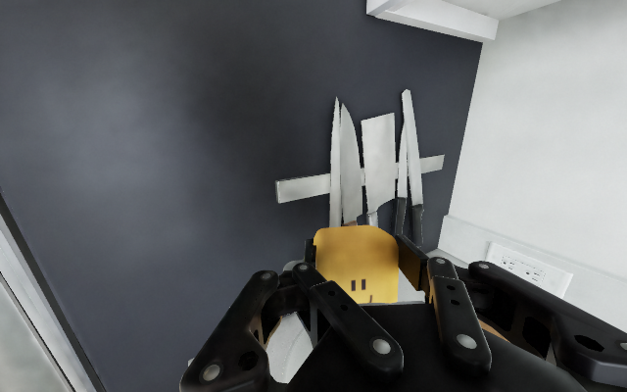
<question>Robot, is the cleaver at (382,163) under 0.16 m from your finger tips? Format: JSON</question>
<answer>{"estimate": false}</answer>
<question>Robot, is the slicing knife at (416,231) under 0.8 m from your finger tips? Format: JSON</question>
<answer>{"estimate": true}</answer>
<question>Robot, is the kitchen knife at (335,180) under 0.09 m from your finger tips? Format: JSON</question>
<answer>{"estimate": false}</answer>
